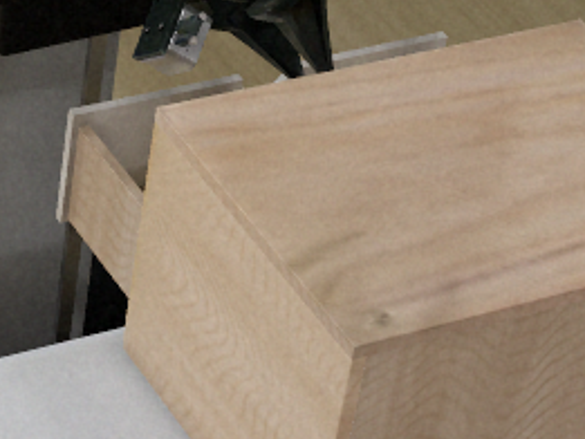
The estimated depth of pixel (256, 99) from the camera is one hundred ninety-three centimetres.
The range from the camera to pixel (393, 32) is three hundred eighty centimetres.
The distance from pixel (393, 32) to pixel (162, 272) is one hundred eighty-eight centimetres.
